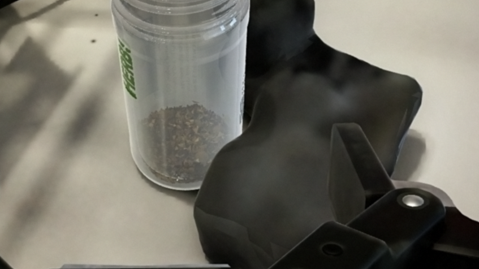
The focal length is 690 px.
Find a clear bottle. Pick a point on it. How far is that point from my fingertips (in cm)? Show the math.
Where the fingertips would meet: at (163, 135), depth ≈ 19.1 cm
Clear bottle: at (181, 68), depth ≈ 23.2 cm
Forward = object depth − fingertip depth = 23.2 − 19.1 = 4.1 cm
Right of the fingertips ≈ 0.4 cm
Down from the fingertips ≈ -2.0 cm
Straight-line distance = √(forward² + right² + down²) = √(4.1² + 0.4² + (-2.0)²) = 4.6 cm
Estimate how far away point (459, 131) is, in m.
0.305
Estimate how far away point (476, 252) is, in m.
0.126
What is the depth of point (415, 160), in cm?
29.5
